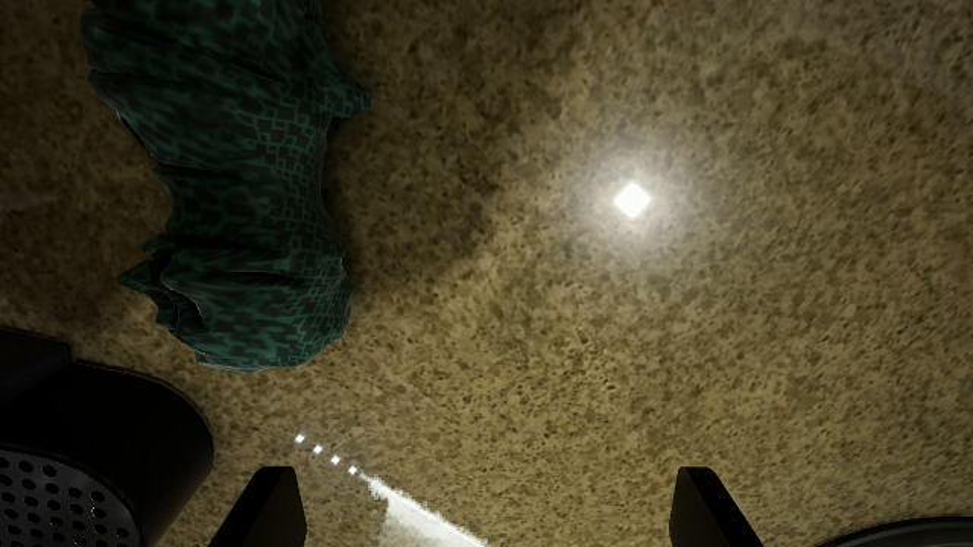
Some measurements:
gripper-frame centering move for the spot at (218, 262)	0.09 m left, 0.04 m up
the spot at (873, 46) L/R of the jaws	Right
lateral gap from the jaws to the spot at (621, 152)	0.06 m right
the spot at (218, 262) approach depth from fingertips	0.05 m
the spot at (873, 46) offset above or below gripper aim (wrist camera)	0.11 m up
